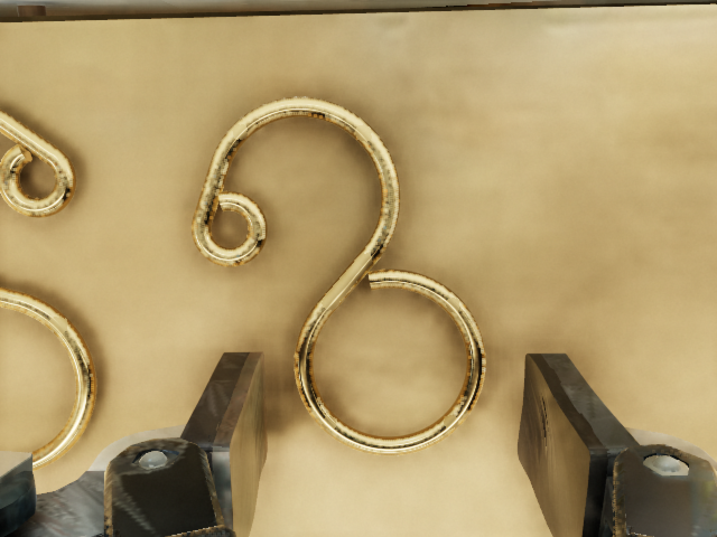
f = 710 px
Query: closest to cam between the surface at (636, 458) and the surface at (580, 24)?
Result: surface at (636, 458)
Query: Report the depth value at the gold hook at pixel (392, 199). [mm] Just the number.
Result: 129
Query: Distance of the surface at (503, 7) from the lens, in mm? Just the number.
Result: 136
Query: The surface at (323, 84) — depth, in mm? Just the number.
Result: 130
